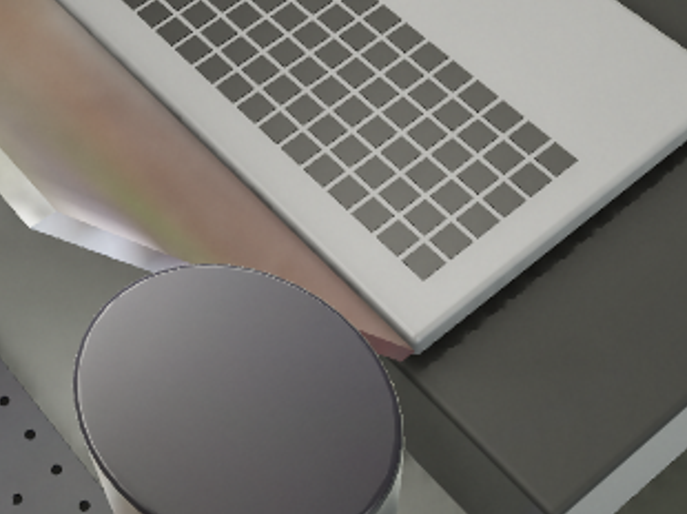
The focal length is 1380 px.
depth at the open laptop at (x=468, y=85): 29.0 inches
distance from camera to the spot at pixel (x=326, y=131): 28.4 inches
the spot at pixel (x=663, y=220) camera range: 28.2 inches
the spot at pixel (x=255, y=98) camera range: 28.8 inches
